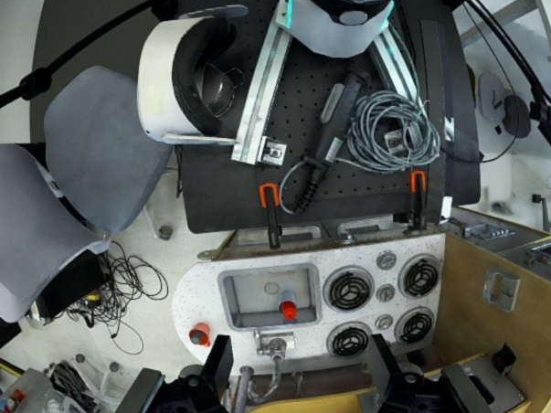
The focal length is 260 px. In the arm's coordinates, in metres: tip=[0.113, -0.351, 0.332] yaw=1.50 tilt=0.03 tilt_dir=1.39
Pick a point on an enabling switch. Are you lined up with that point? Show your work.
Enabling switch: pixel (355, 94)
Spot straight below the gripper: (289, 222)
Offset right in the image: about 0.101 m
Offset up in the image: about 0.212 m
Image right, in the arm's axes = (cos(yaw), sin(yaw)) = (cos(1.50), sin(1.50)) = (0.071, 0.997)
Image up, in the arm's axes = (-sin(yaw), cos(yaw)) = (-0.997, 0.071)
Move = offset right * image right + offset up * image up = 0.101 * (0.071, 0.997) + 0.212 * (-0.997, 0.071) = (-0.204, 0.116) m
Target = tip + move = (0.113, -0.351) + (-0.204, 0.116) = (-0.091, -0.235) m
Distance to move = sqrt((-0.204)^2 + 0.116^2) = 0.235 m
Lined up (within 0.02 m)? 0.235 >= 0.02, so no
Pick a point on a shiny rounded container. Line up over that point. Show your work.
Shiny rounded container: pixel (212, 93)
Spot straight below the gripper: (289, 222)
Offset right in the image: about -0.118 m
Offset up in the image: about 0.213 m
Image right, in the arm's axes = (cos(yaw), sin(yaw)) = (cos(1.50), sin(1.50)) = (0.071, 0.997)
Image up, in the arm's axes = (-sin(yaw), cos(yaw)) = (-0.997, 0.071)
Move = offset right * image right + offset up * image up = -0.118 * (0.071, 0.997) + 0.213 * (-0.997, 0.071) = (-0.221, -0.103) m
Target = tip + move = (0.113, -0.351) + (-0.221, -0.103) = (-0.108, -0.454) m
Distance to move = sqrt((-0.221)^2 + (-0.103)^2) = 0.244 m
Lined up before the move (within 0.02 m)? 0.244 >= 0.02, so no
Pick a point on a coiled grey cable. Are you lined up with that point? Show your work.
Coiled grey cable: pixel (397, 111)
Spot straight below the gripper: (289, 222)
Offset right in the image: about 0.172 m
Offset up in the image: about 0.190 m
Image right, in the arm's axes = (cos(yaw), sin(yaw)) = (cos(1.50), sin(1.50)) = (0.071, 0.997)
Image up, in the arm's axes = (-sin(yaw), cos(yaw)) = (-0.997, 0.071)
Move = offset right * image right + offset up * image up = 0.172 * (0.071, 0.997) + 0.190 * (-0.997, 0.071) = (-0.177, 0.185) m
Target = tip + move = (0.113, -0.351) + (-0.177, 0.185) = (-0.064, -0.166) m
Distance to move = sqrt((-0.177)^2 + 0.185^2) = 0.256 m
Lined up (within 0.02 m)? 0.256 >= 0.02, so no
